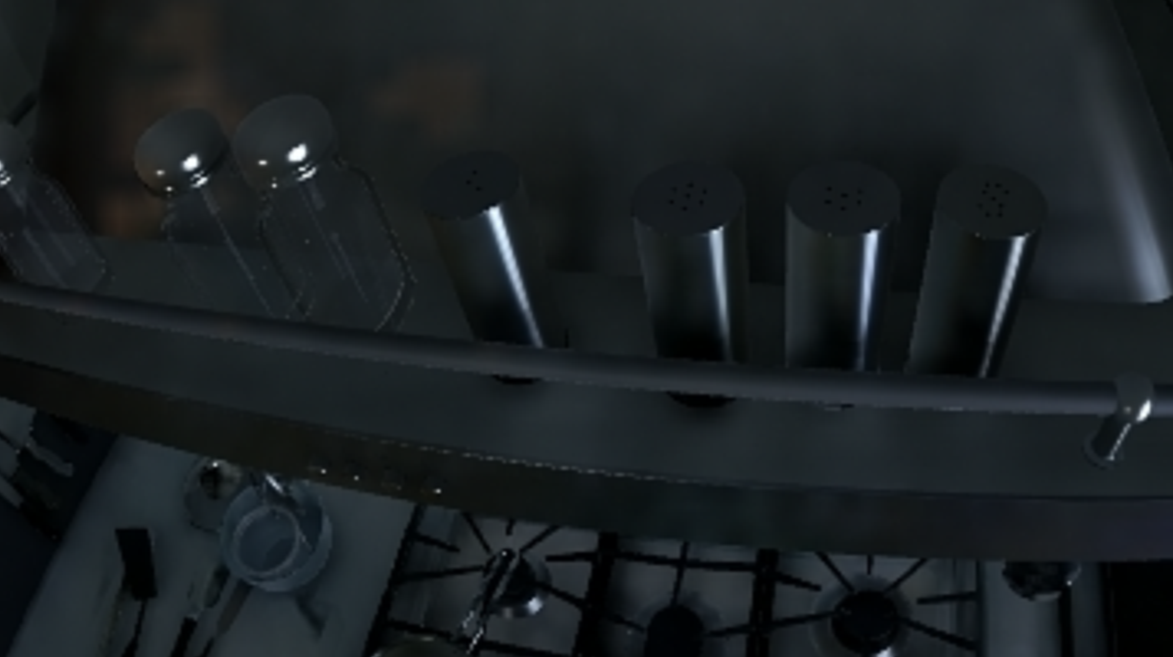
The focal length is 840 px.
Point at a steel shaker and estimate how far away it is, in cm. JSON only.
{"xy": [694, 300], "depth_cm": 24.0}
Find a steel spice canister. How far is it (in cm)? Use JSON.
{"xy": [961, 261], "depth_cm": 22.5}
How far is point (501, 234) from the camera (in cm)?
24.2
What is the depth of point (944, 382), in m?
0.237
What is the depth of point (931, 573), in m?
1.045
